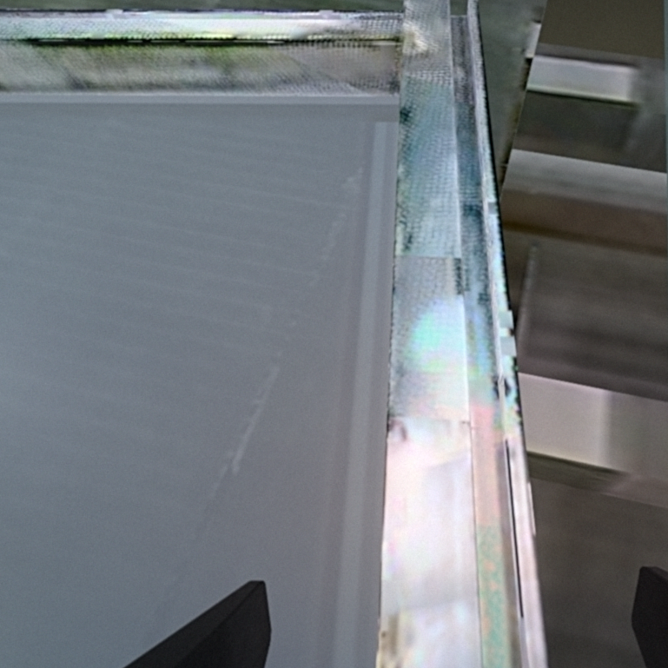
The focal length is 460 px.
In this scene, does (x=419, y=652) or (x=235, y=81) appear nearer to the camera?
(x=419, y=652)

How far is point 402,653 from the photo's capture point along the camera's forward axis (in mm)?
91

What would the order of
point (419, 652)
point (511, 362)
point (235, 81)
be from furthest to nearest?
point (235, 81), point (511, 362), point (419, 652)

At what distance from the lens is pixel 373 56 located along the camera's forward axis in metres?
0.235

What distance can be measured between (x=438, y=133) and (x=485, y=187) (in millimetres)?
32

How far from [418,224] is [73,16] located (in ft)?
0.756

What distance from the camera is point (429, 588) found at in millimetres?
97

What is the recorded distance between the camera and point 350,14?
0.831 feet

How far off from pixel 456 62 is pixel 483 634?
0.249 meters

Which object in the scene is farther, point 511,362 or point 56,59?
point 56,59

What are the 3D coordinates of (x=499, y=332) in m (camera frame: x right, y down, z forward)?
(0.054, 0.000, 0.135)

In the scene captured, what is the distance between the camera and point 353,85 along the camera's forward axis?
0.813 feet

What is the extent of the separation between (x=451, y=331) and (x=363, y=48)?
16.5 centimetres

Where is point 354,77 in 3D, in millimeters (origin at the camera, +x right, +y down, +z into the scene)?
(17, -125, 245)

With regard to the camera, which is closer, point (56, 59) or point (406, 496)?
point (406, 496)

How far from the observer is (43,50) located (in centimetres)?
26.5

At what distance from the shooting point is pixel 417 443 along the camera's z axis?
0.117 m

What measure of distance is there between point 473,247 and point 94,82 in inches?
8.58

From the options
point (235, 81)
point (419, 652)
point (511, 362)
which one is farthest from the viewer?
point (235, 81)

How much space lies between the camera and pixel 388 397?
5.01 inches

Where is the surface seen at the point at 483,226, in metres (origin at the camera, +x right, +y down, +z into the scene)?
(0.061, -0.040, 0.172)

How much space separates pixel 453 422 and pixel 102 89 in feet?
0.846

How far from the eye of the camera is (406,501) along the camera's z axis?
109 millimetres
